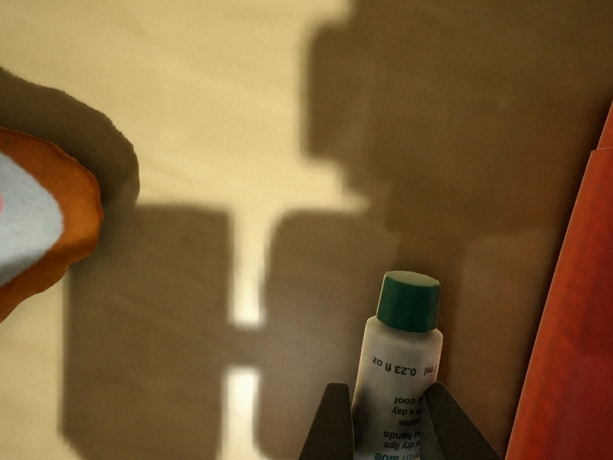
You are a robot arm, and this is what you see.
camera-to-spot at pixel column 460, row 452 distance (inches): 3
the spot at pixel column 431, row 392 depth from viewpoint (inches): 3
distance camera to the spot at pixel column 305, row 133 (inches): 5
the spot at pixel column 460, row 452 to the spot at pixel column 78, row 18 dist (inches): 5
the spot at pixel column 160, row 191 distance to camera (inches): 5
lens-to-spot at pixel column 78, row 18 distance (inches): 5
the spot at pixel column 496, row 163 camera range (inches): 5
depth of the spot at pixel column 128, row 50 (inches): 5
